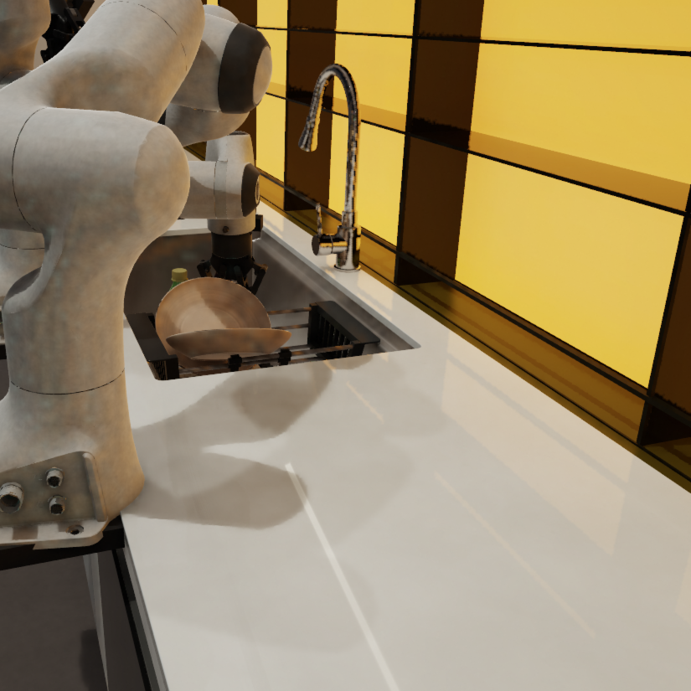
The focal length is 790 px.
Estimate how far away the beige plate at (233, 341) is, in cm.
122.7
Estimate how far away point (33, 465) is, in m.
0.731
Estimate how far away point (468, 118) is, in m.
1.362
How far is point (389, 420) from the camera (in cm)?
96.0
